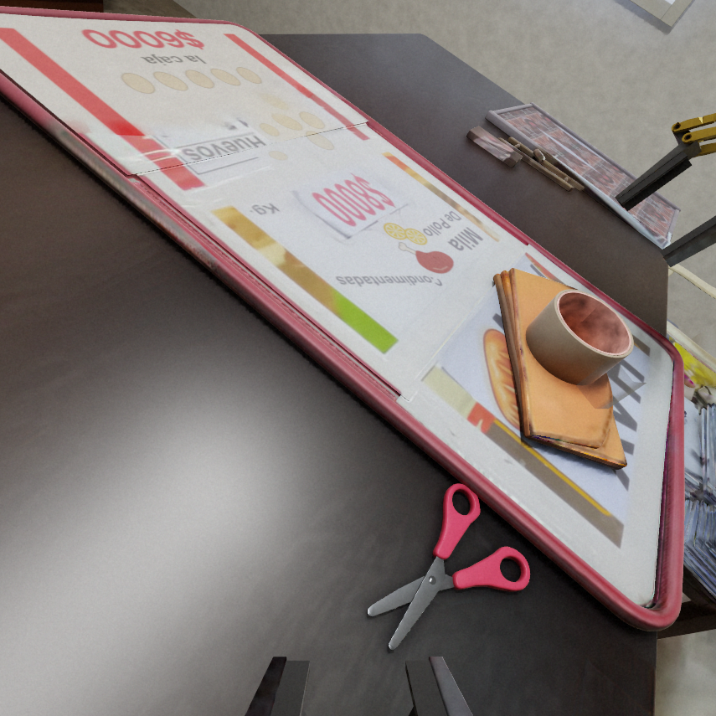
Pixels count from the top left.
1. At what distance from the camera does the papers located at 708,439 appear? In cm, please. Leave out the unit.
97.3
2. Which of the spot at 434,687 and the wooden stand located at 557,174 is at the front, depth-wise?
spot at 434,687
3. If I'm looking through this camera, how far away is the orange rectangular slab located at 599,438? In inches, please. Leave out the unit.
15.8
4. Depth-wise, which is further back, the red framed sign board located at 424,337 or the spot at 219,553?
red framed sign board located at 424,337
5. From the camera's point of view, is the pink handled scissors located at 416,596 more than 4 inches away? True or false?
True.
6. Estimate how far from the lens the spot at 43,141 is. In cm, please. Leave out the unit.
40.8
